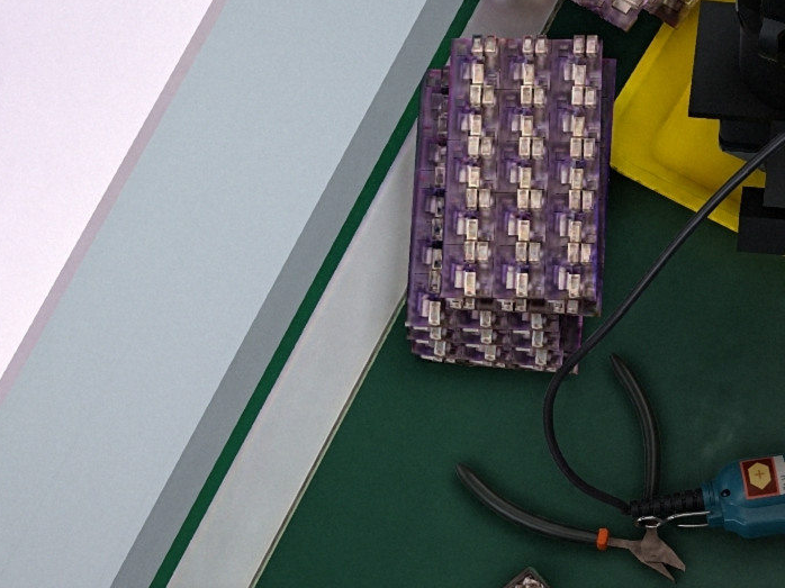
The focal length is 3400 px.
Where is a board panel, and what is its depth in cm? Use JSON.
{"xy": [579, 129], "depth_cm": 174.1}
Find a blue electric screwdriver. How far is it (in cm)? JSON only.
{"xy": [734, 496], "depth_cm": 169.8}
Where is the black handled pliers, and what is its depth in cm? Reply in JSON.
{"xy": [652, 544], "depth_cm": 171.9}
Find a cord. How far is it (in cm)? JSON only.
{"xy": [662, 260], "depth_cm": 157.5}
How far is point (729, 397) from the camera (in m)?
1.752
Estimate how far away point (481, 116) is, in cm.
174.7
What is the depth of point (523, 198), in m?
1.731
